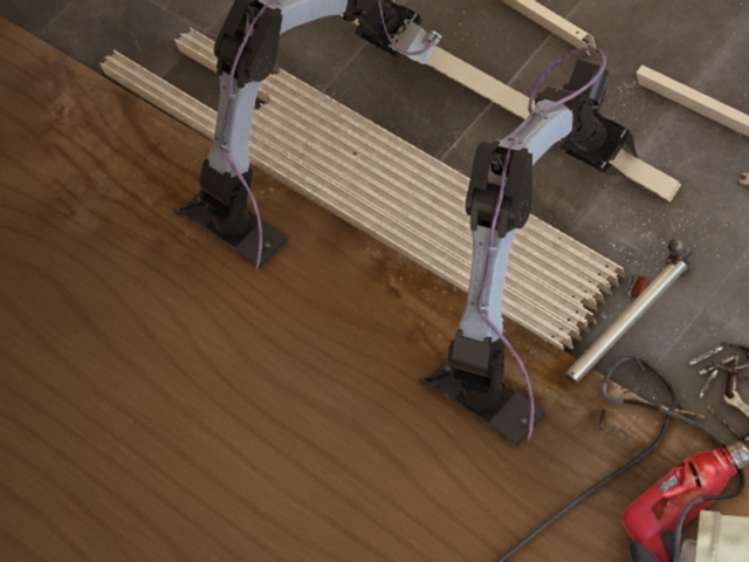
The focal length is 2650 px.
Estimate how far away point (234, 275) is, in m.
4.74
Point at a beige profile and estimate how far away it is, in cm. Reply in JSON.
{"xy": [658, 84], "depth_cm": 476.2}
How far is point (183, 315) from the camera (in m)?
4.72
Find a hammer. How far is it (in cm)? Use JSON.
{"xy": [680, 251], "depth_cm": 450.8}
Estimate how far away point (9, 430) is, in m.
4.67
